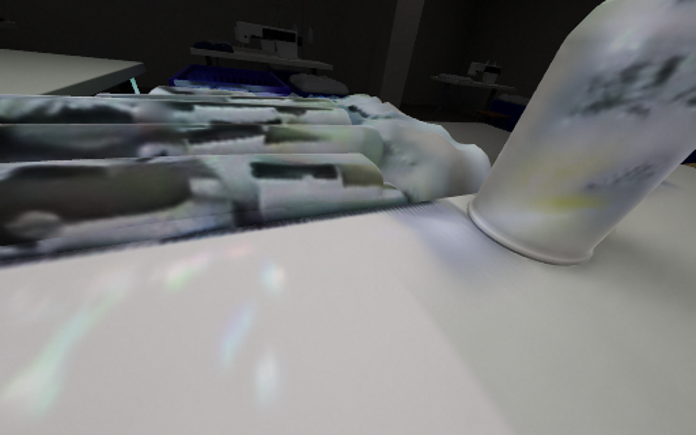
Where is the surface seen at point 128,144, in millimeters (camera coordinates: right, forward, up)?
(-173, 175, 57)

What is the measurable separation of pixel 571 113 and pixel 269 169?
8.12 inches

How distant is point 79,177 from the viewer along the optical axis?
0.462 ft

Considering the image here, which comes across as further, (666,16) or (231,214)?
(231,214)

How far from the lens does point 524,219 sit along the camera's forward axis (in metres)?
0.164

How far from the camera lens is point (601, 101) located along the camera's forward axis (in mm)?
120

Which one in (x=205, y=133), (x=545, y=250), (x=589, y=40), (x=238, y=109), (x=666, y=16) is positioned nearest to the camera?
(x=666, y=16)

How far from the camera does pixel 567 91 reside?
132 millimetres

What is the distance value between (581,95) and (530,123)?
29 millimetres

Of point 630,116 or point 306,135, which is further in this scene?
point 306,135

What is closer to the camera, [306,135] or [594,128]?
[594,128]

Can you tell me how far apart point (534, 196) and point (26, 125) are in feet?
1.207

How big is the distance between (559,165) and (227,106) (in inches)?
10.98

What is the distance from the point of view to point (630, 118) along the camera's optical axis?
11.6 cm

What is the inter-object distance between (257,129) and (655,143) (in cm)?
27.4

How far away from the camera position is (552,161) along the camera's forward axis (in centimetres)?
14.3

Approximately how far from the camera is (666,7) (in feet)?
0.330

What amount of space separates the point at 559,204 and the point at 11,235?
336 millimetres

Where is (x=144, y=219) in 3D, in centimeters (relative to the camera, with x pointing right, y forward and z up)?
(-14.2, 15.5, -0.1)

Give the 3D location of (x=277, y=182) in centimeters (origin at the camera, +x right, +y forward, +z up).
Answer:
(-5.8, 18.4, 2.9)

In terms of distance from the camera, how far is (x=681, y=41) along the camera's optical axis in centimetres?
9.9

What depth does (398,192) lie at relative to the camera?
243mm

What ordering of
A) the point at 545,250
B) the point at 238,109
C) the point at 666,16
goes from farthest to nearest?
the point at 238,109 → the point at 545,250 → the point at 666,16
